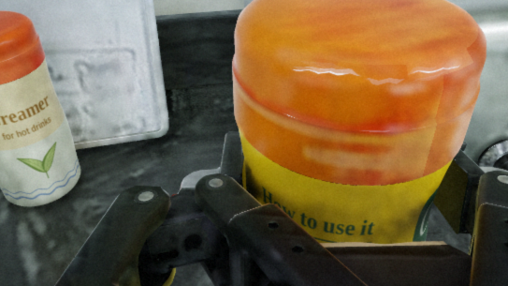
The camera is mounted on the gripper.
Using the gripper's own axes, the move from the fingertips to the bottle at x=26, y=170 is 23.1cm to the left, 10.2cm down and 17.3cm forward.
